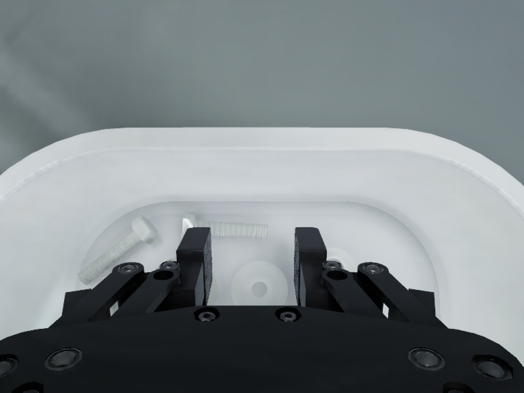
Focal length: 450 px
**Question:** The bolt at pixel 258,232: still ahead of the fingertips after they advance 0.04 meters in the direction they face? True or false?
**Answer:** False.

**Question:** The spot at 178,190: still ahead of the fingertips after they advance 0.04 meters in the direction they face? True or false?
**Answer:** False.

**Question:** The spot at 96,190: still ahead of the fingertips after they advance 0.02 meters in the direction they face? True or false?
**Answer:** False.

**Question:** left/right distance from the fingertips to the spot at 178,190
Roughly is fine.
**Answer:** Left 3 centimeters.

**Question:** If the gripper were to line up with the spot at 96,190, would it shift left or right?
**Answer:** Left.

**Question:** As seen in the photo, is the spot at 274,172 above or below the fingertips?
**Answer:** Above.

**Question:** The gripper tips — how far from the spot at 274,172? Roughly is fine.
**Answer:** 3 centimeters.

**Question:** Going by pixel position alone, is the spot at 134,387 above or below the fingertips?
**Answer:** Below.

